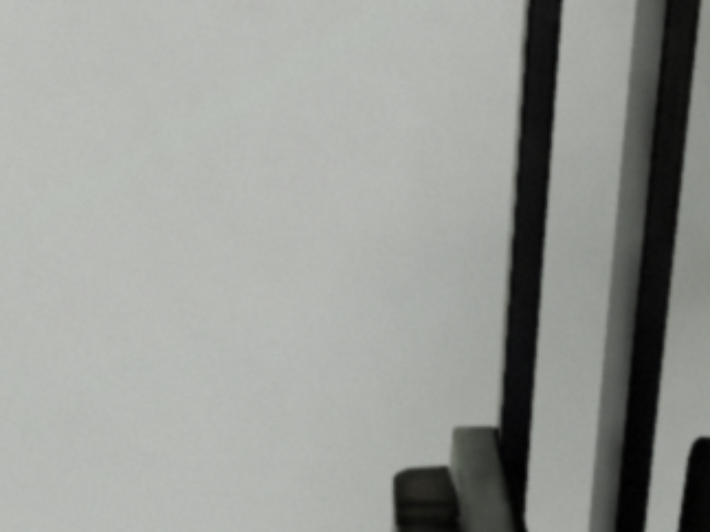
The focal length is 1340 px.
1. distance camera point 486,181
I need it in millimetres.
Close to 392 millimetres.
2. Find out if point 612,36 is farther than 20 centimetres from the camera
Yep
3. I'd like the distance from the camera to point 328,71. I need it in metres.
Depth: 0.387 metres.
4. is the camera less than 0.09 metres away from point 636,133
Nope
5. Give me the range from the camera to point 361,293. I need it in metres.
It's about 0.407 metres away.
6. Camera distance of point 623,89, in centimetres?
It's 38.0 centimetres away.
